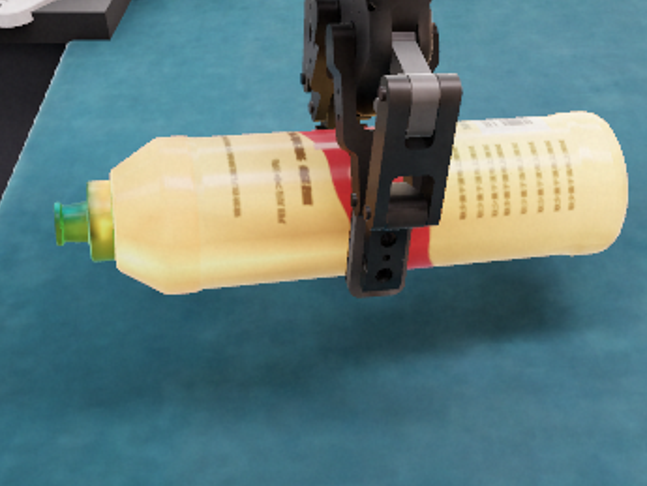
Let me know the depth of point column 334, row 425. That's 459 millimetres.
How much more depth does point column 308, row 336 have than point column 385, row 124? Around 140 millimetres deeper.
From the camera's point of view, is the yellow bottle at column 291, row 214 more than 200 millimetres away? Yes
Distance of point column 589, row 211 from the lens? Maybe 442 millimetres.
